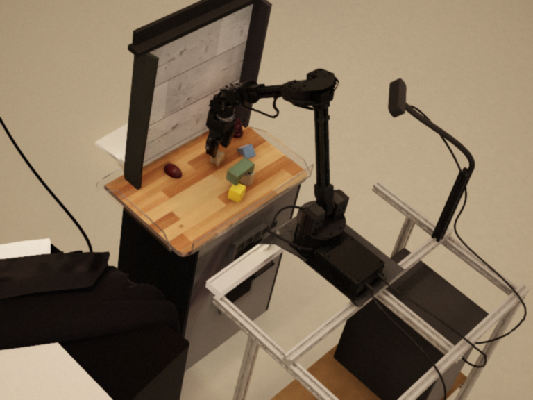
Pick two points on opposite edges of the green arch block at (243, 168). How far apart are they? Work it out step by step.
Actual size ≈ 6.7 cm
Edge pixels: (228, 180), (252, 162)
Size in pixels = √((252 - 228)² + (180 - 162)²) = 30 px
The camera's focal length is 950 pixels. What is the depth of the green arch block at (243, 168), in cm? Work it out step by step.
Depth = focal length · actual size / size in pixels = 950 · 6.7 / 30 = 212.2 cm
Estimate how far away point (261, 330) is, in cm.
187.3
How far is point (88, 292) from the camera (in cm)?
188.7
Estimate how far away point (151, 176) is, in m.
2.103
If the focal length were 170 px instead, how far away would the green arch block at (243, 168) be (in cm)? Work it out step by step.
Depth = focal length · actual size / size in pixels = 170 · 6.7 / 30 = 38.0 cm
